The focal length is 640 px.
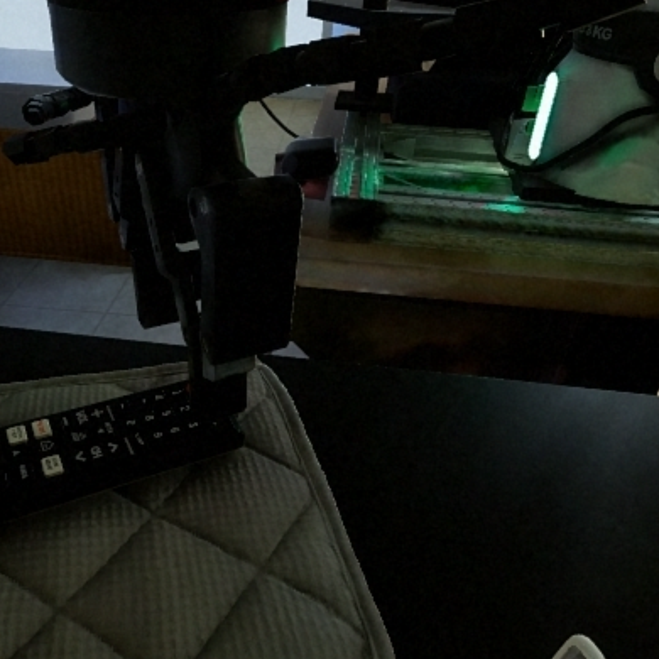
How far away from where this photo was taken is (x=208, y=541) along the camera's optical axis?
0.833 feet

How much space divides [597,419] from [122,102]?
11.65 inches

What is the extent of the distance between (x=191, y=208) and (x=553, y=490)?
23.2 cm

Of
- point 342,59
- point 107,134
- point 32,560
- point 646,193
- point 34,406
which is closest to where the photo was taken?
point 342,59

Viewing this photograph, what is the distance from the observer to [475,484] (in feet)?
1.06

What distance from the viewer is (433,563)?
280mm

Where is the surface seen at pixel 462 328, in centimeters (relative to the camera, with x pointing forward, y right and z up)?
(59.3, 11.5, 0.1)

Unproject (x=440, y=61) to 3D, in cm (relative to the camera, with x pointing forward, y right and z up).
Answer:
(83.7, 13.6, 34.1)

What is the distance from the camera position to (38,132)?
21.5 cm

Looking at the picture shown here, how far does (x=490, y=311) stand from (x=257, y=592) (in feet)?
1.30

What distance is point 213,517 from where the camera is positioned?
26.2 cm

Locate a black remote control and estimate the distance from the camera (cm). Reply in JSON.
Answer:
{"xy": [5, 487], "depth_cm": 23.7}

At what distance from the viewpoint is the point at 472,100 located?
0.74m

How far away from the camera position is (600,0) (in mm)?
117

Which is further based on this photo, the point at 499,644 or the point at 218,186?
the point at 499,644

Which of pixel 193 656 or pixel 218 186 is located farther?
pixel 193 656

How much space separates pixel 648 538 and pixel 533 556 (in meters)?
0.06

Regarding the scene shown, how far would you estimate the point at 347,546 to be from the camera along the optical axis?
263mm
